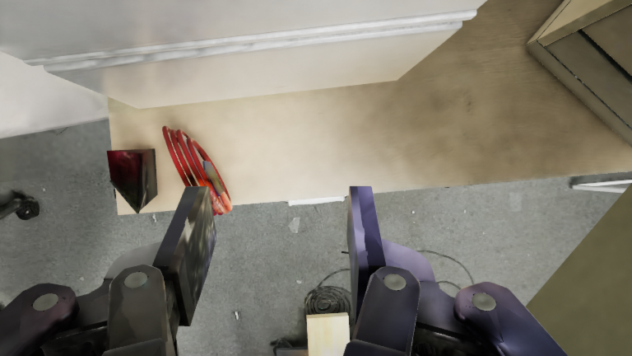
Question: How much lateral travel brings the tool tip in line with the spot at 615,310?
A: left: 16.6 centimetres B: right: 16.6 centimetres
Answer: B

Question: In this image, how far are the gripper's fingertips from the spot at 445,29?
A: 35.1 centimetres B: 142.0 centimetres C: 70.6 centimetres
Answer: A

Question: Quick sanity check: is the spot at 276,44 closer than 40 centimetres to the end effector tips?
A: No B: Yes
Answer: B

